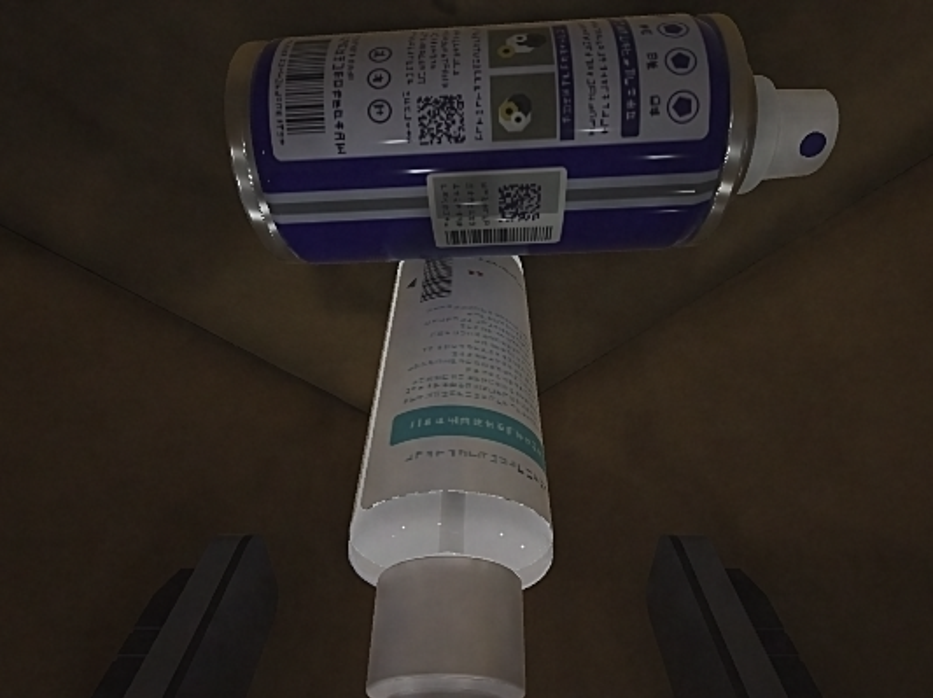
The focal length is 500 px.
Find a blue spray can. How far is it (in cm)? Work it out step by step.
Position in the image: (645, 133)
Opposite edges: (229, 158), (838, 121)
Apparent span = √((838 − 229)² + (158 − 121)²) = 610 px
Real span ≈ 11.4 cm
Distance from the camera = focal length × real span / apparent span = 500 × 11.4 / 610 = 9.3 cm
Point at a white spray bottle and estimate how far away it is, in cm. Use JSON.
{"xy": [480, 471], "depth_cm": 8.8}
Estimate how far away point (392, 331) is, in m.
0.123
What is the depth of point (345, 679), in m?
0.149
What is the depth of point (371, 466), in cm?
9.6
